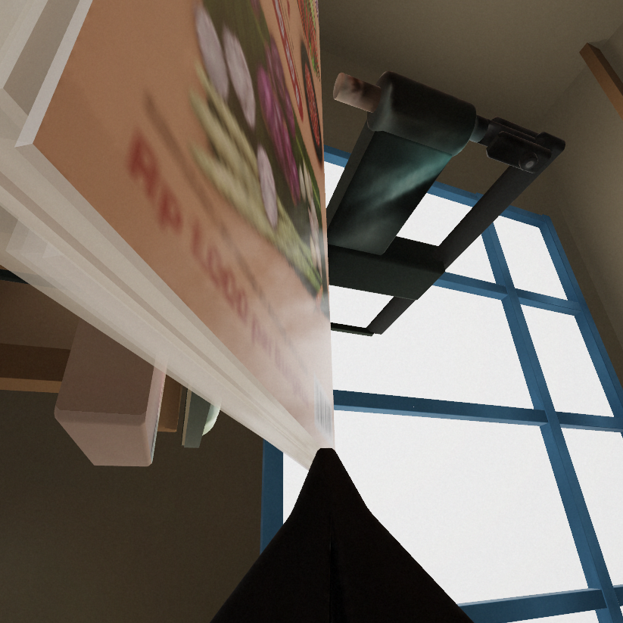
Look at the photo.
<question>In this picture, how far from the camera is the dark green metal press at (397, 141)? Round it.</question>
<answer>About 32cm from the camera.</answer>
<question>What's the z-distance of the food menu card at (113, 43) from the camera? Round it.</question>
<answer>It's roughly 4cm from the lens.</answer>
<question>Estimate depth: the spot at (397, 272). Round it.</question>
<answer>It's 46cm away.</answer>
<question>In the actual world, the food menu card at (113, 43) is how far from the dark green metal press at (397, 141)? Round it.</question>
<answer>About 32cm apart.</answer>
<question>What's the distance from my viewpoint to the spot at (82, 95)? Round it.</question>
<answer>The spot at (82, 95) sits about 3cm away.</answer>
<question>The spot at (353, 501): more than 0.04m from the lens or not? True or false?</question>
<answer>True</answer>
